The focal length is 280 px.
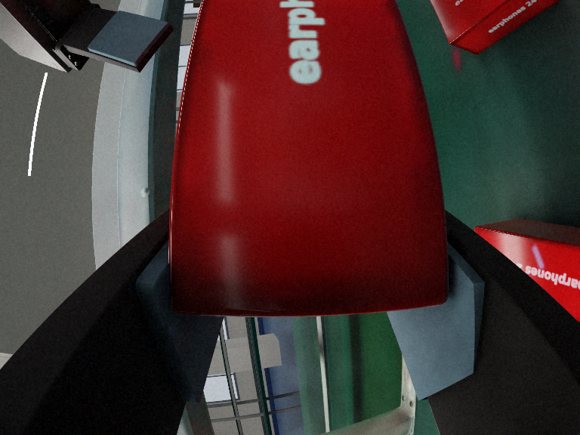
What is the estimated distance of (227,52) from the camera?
41mm

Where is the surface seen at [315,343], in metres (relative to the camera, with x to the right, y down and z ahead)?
(0.072, 0.361, 0.757)

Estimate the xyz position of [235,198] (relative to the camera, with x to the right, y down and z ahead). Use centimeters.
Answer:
(-0.7, -0.3, 3.8)

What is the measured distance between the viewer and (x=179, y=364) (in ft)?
0.124

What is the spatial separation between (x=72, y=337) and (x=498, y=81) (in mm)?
289

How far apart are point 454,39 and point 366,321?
17.68 inches

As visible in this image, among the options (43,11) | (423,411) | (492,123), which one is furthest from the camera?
(423,411)

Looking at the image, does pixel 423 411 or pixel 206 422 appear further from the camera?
pixel 206 422

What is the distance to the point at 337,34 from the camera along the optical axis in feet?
0.136

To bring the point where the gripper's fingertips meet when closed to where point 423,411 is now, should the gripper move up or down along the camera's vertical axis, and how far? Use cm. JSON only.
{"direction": "down", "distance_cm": 26.0}

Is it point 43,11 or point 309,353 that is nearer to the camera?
point 43,11

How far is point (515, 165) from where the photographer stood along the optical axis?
0.596 ft

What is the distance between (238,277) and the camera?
3.6 centimetres

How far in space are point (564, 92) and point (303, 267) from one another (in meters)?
0.235

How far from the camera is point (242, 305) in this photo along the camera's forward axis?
0.117 ft

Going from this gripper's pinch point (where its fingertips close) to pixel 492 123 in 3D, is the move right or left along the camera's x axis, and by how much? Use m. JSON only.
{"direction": "right", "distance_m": 0.175}

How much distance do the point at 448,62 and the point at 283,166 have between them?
11.72 inches

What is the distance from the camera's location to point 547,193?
0.506 ft

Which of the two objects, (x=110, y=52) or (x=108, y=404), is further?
(x=110, y=52)

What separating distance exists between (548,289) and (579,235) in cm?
4.3

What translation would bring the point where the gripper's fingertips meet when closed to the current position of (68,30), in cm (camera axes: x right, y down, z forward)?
(-13.6, -11.8, 3.5)

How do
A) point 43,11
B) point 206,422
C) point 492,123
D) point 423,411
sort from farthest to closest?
point 206,422 → point 423,411 → point 492,123 → point 43,11

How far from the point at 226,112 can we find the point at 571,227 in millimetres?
226

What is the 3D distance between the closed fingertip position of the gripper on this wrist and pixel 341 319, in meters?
0.568

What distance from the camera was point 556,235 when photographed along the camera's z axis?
0.117 m

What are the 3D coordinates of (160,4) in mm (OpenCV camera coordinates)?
(-218, -359, 351)

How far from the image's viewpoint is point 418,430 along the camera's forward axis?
30.1 centimetres
